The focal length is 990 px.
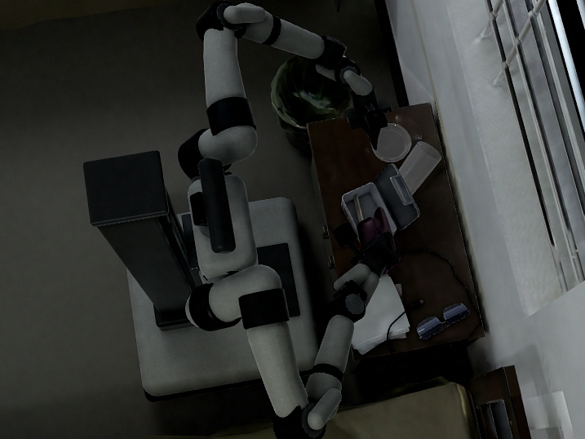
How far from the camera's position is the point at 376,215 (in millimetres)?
2276

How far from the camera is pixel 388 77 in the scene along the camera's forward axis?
297.9 centimetres

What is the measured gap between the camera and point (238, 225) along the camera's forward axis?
1932 millimetres

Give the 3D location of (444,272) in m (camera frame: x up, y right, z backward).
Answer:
(-0.126, 0.364, -2.381)

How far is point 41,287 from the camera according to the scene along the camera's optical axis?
2.805 m

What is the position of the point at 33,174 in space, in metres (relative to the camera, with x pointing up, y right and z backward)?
(0.132, -0.757, -2.889)

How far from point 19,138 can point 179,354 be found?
0.852 meters

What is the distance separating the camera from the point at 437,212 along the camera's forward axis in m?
2.418

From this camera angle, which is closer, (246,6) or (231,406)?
(246,6)

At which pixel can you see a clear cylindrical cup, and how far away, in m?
(417, 174), 2.375 m

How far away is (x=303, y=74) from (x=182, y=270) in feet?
2.949

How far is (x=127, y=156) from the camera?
1.626 m

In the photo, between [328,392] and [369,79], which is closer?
[328,392]

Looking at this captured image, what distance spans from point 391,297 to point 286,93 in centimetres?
72.7

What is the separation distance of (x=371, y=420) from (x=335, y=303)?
349mm

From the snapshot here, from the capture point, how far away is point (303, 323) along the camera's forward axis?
2597mm

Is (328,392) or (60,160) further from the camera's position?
(60,160)

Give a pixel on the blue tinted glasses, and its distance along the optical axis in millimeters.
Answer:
[456,315], 2338 millimeters

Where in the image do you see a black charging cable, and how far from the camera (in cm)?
(415, 303), 235.0 cm

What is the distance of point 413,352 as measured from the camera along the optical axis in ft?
7.983
